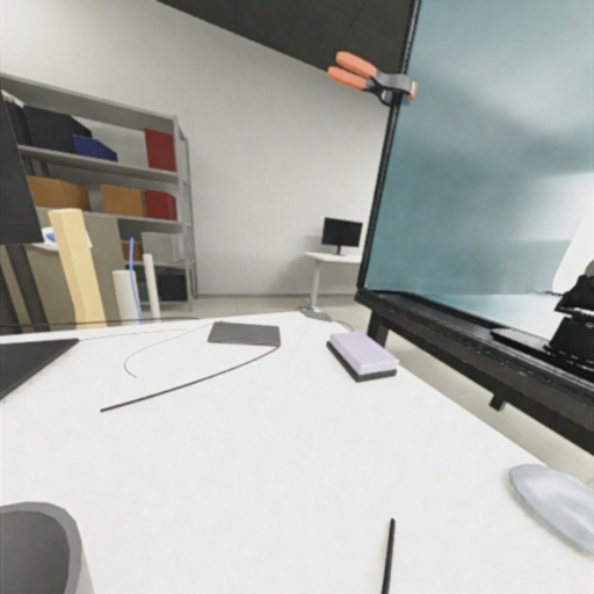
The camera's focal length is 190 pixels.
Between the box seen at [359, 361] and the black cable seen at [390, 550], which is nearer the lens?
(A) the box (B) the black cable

(B) the black cable

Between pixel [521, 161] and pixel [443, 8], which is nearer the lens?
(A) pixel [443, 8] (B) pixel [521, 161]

(A) pixel [443, 8]

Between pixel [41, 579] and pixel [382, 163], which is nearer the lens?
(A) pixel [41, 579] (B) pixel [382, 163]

(A) pixel [41, 579]

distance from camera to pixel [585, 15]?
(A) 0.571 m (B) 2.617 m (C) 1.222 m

(A) 0.571 m

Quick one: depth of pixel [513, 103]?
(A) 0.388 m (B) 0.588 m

(B) 0.588 m

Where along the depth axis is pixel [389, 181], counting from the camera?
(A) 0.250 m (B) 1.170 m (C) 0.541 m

(C) 0.541 m

